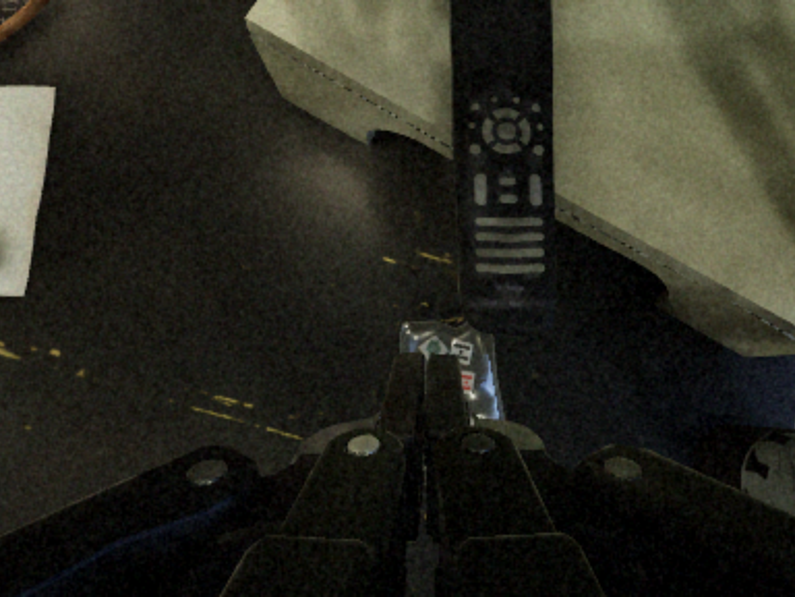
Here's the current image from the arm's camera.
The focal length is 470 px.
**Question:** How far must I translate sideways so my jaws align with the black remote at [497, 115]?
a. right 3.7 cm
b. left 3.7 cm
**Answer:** a

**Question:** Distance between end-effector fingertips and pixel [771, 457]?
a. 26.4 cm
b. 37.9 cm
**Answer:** a

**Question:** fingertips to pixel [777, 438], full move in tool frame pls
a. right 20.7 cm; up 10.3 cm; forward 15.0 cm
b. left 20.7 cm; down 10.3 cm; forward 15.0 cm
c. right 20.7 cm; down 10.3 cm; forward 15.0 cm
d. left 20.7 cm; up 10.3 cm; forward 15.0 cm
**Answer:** c

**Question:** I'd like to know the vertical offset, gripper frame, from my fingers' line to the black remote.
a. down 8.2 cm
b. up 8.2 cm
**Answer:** b

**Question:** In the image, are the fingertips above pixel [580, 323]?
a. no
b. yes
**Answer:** a

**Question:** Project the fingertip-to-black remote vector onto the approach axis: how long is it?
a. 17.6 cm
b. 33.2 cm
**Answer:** a

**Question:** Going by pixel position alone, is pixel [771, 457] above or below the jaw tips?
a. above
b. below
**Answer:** b

